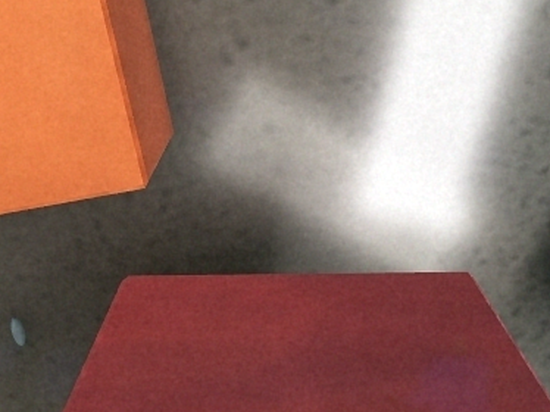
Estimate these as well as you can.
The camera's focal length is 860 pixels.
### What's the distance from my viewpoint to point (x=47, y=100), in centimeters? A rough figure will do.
17 cm

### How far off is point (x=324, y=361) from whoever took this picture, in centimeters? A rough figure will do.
11 cm

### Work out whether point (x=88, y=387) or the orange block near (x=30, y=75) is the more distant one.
The orange block near (x=30, y=75)

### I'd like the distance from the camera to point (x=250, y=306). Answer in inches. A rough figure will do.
5 in

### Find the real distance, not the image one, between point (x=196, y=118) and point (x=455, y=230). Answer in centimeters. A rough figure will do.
8 cm

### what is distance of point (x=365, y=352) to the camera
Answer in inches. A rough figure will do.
4 in

